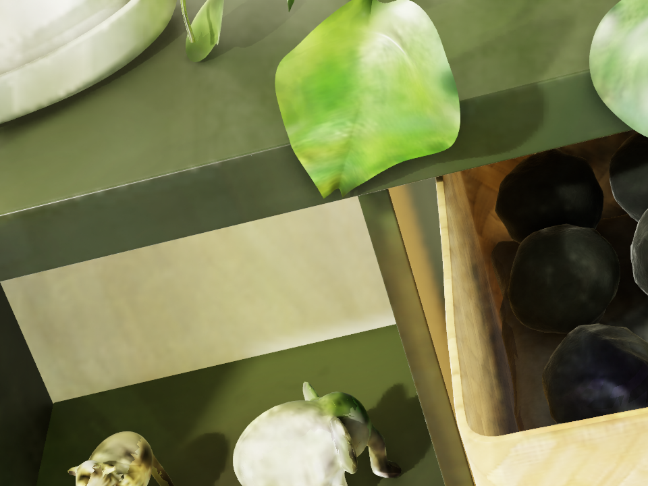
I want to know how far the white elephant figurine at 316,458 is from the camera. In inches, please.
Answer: ~45 in
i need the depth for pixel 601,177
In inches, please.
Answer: ~40 in
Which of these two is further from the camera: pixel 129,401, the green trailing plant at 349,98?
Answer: pixel 129,401
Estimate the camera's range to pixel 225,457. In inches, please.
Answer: ~50 in
